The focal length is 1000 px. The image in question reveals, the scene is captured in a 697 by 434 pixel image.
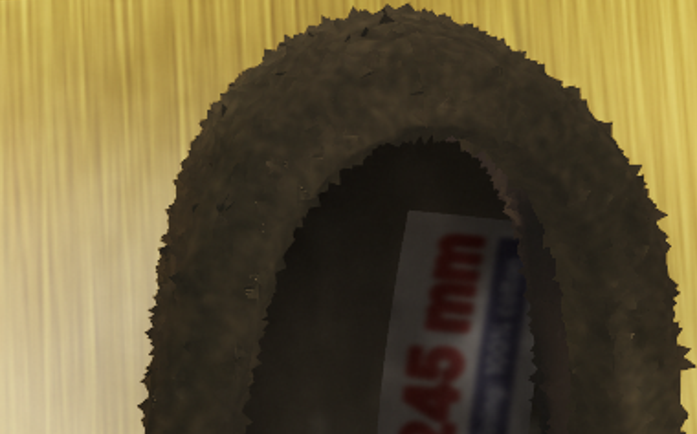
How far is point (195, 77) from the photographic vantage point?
28.9 centimetres

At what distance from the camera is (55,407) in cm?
28.0

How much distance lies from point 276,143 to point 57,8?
0.625 feet

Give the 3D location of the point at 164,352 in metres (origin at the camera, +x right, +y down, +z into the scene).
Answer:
(-0.024, 0.017, 0.127)

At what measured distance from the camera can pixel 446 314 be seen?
0.536 feet

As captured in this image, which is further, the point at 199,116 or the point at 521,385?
the point at 199,116

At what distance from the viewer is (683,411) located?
0.429 ft

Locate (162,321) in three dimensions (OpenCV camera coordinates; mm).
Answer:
(-24, 14, 128)

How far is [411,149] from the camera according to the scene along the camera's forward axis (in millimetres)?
164

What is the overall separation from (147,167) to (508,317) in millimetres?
151

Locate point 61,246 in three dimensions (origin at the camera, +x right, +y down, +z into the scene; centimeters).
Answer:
(-8.3, 0.8, 28.3)

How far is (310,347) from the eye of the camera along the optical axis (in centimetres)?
16.4

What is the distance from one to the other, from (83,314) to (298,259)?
0.451ft

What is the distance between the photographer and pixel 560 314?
136 mm

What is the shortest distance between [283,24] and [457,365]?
0.510ft

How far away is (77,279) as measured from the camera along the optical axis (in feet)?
0.93

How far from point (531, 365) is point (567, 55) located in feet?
0.51

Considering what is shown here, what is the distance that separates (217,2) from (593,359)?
0.19 metres

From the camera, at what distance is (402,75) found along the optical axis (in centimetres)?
12.1
